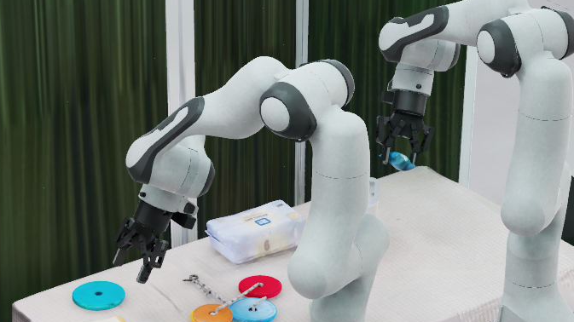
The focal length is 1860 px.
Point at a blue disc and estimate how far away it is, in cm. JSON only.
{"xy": [240, 309], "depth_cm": 407.6}
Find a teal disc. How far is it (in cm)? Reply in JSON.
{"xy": [92, 298], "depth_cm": 412.0}
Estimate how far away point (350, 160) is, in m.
3.477
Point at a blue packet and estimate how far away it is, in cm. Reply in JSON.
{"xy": [399, 158], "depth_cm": 417.3}
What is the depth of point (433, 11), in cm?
397.4
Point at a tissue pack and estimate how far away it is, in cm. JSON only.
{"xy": [268, 227], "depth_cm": 430.0}
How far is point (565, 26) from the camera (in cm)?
377.5
